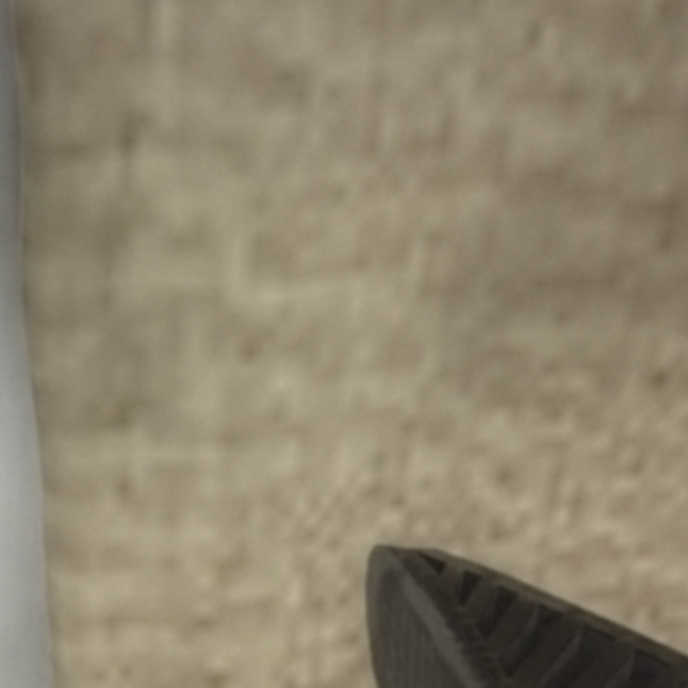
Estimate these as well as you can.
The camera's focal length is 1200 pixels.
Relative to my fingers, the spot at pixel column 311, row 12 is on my right.
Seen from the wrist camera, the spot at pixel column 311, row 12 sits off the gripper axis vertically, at 4 centimeters up.
